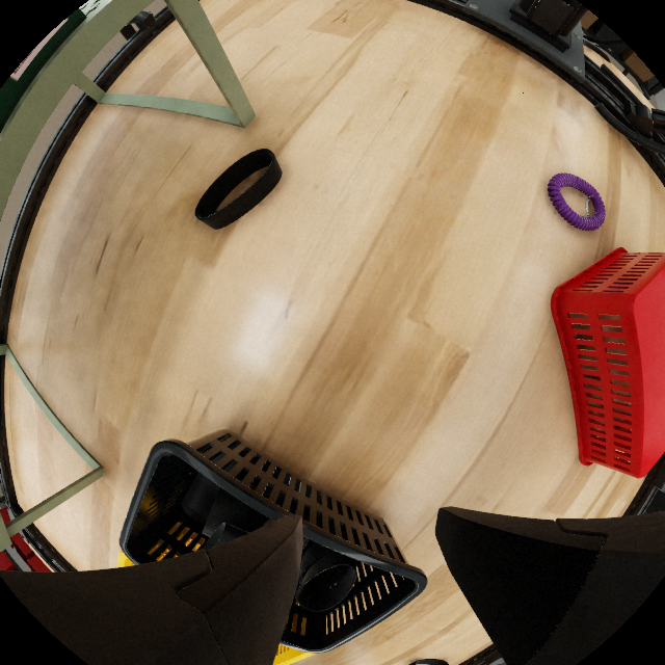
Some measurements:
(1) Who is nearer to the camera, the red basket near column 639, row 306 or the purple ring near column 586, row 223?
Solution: the red basket
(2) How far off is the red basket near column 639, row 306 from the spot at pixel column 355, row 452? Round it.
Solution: roughly 7 in
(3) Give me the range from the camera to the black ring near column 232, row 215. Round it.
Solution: roughly 6 in
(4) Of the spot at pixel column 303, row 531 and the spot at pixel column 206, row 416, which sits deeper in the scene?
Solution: the spot at pixel column 206, row 416
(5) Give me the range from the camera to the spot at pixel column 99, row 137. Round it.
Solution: roughly 6 in
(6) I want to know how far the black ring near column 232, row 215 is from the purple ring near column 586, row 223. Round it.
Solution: roughly 9 in
